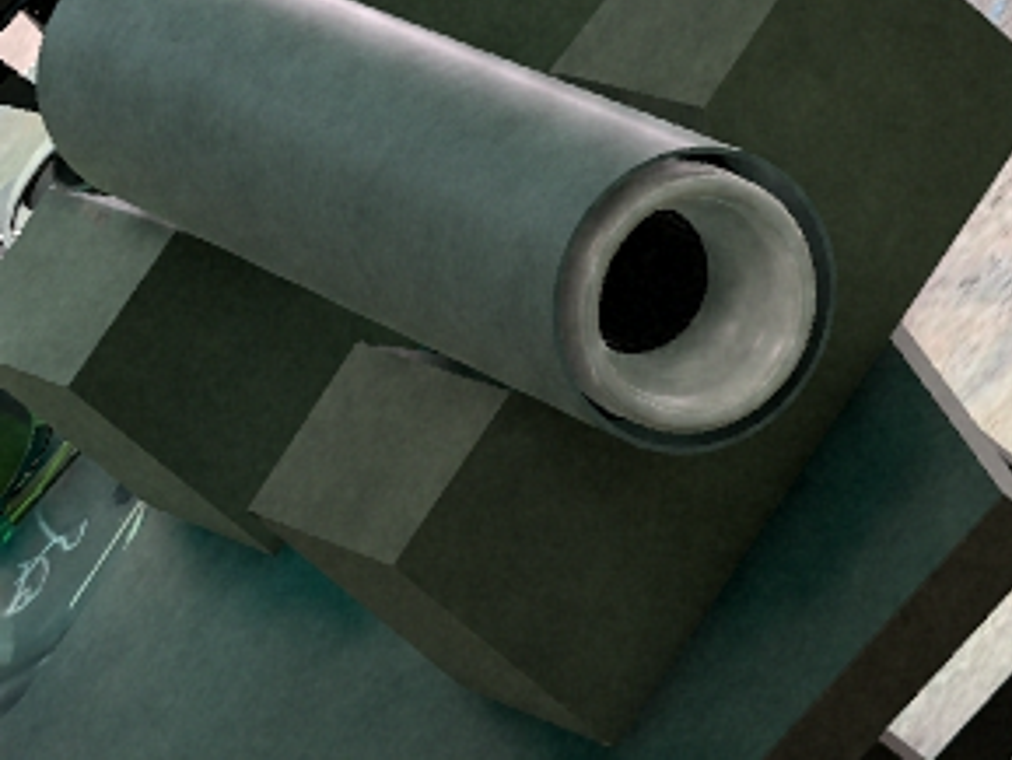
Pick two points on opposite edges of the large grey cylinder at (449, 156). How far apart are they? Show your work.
Physical span ≈ 12.9 cm
Edges: (374, 321), (495, 56)
Apparent span = √((495 − 374)² + (321 − 56)²) = 291 px
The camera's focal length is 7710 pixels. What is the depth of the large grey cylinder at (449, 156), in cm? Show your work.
Distance = focal length × physical span ÷ apparent span = 7710 × 12.9 ÷ 291 = 341.8 cm
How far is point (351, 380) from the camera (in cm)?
345.5
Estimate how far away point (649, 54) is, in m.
3.443
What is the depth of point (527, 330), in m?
3.229
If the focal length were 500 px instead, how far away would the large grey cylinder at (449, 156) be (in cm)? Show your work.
Distance = focal length × physical span ÷ apparent span = 500 × 12.9 ÷ 291 = 22.2 cm
